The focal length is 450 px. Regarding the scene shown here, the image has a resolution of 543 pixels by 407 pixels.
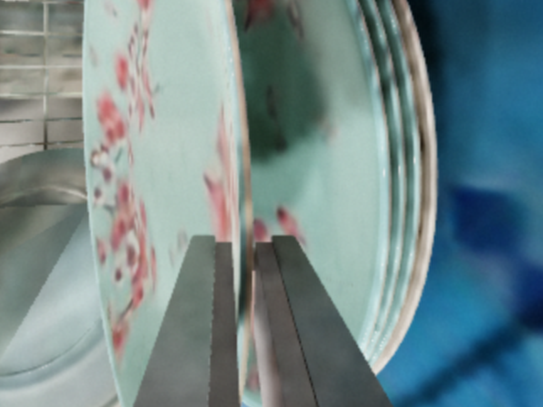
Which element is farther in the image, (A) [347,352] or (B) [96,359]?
(B) [96,359]

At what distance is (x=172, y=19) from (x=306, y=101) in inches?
2.22

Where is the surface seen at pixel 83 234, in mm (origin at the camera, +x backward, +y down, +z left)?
(-317, 22, 136)

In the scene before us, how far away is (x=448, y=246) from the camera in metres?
0.148

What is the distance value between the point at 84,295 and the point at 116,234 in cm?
7.7

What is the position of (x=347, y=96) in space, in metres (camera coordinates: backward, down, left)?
(-0.125, -0.030, -0.021)

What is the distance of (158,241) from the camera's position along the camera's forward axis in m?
0.193

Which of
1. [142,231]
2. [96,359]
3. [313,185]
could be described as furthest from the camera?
[96,359]

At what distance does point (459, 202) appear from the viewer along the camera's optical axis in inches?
5.53

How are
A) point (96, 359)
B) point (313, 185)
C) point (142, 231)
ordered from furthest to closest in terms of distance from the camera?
1. point (96, 359)
2. point (142, 231)
3. point (313, 185)

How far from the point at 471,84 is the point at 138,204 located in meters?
0.158

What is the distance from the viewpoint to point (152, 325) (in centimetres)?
20.5

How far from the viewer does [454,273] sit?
14.8 cm

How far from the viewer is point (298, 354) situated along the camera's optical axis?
0.174 ft

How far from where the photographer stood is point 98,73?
242mm

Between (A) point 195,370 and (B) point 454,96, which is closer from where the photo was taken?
(A) point 195,370

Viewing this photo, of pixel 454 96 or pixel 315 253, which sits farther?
pixel 315 253

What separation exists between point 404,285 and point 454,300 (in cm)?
3.3

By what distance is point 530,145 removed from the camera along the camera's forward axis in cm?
11.9

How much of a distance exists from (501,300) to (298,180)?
71mm

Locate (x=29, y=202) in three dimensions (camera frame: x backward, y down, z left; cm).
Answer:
(-32.5, -0.1, 18.3)

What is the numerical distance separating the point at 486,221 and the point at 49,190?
0.989 ft

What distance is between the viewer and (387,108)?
4.42 inches
